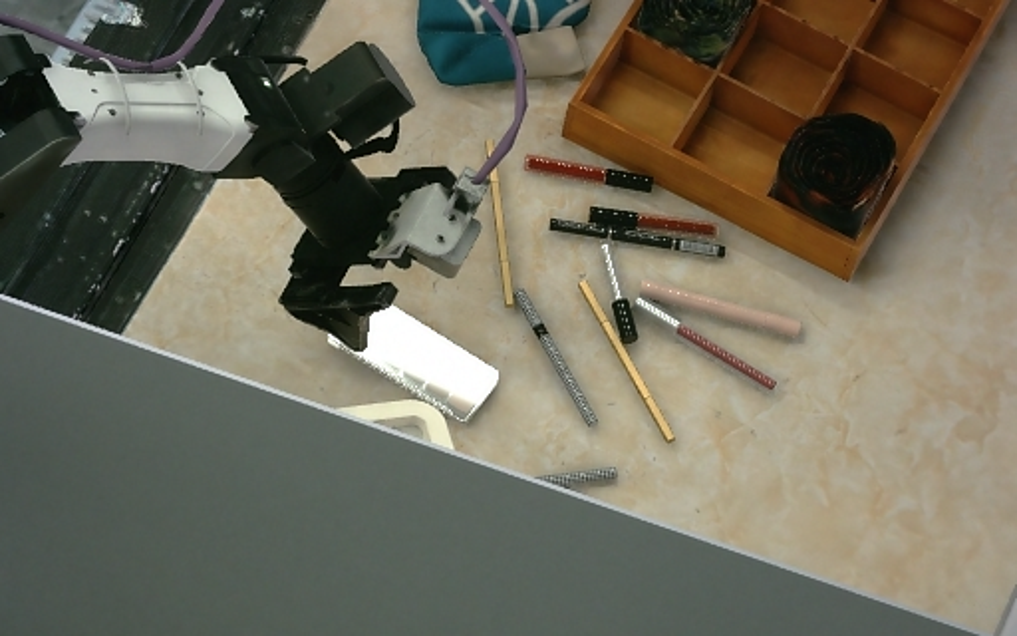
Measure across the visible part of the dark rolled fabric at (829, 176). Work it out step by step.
Real size: about 9.5 cm
Opposite edges: (809, 216), (862, 115)
Size in pixels = sqrt((862 - 809)^2 + (216 - 115)^2) = 114 px
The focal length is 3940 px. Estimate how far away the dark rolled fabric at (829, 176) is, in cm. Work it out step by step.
Depth = focal length * real size / size in pixels = 3940 * 9.5 / 114 = 328.3 cm
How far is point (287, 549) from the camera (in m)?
2.144
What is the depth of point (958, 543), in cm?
304.8
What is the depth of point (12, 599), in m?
2.356
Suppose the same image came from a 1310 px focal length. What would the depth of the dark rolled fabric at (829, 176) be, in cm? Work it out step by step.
Depth = focal length * real size / size in pixels = 1310 * 9.5 / 114 = 109.2 cm
